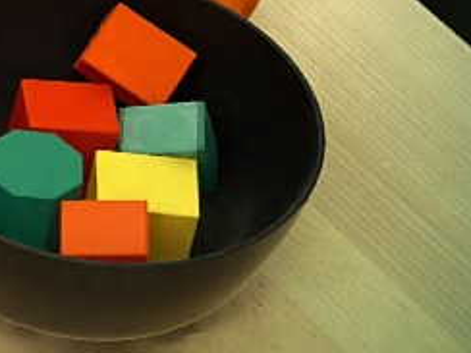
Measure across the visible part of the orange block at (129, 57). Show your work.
Real size ~ 3.8 cm
Opposite edges: (94, 34), (175, 87)
Apparent size = sqrt((175 - 94)**2 + (87 - 34)**2) = 97 px
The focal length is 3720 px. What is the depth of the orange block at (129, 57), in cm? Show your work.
Depth = focal length * real size / apparent size = 3720 * 3.8 / 97 = 145.7 cm
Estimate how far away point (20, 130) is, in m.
1.414
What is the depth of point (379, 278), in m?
1.432
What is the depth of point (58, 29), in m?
1.465
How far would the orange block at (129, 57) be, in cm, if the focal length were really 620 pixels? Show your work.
Depth = focal length * real size / apparent size = 620 * 3.8 / 97 = 24.3 cm
